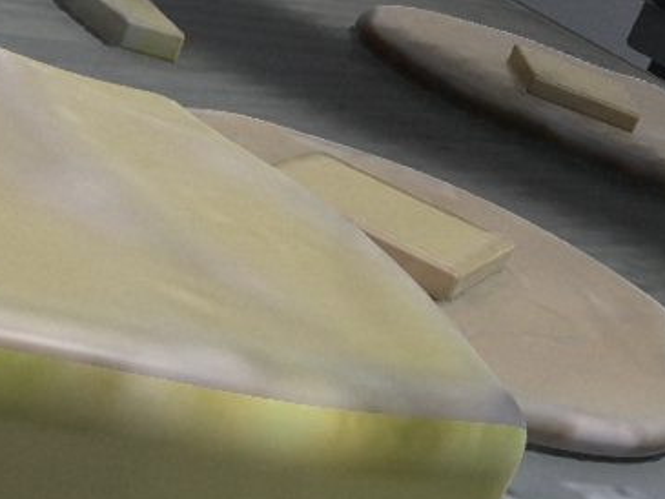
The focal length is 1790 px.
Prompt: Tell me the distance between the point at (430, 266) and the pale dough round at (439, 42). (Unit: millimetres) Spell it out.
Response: one hundred eighty millimetres

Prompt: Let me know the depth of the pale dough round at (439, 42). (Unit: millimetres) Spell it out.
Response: four hundred twenty-eight millimetres

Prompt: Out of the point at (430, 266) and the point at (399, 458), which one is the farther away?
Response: the point at (430, 266)

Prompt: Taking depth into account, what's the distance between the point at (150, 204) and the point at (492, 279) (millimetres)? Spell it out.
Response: one hundred forty-two millimetres

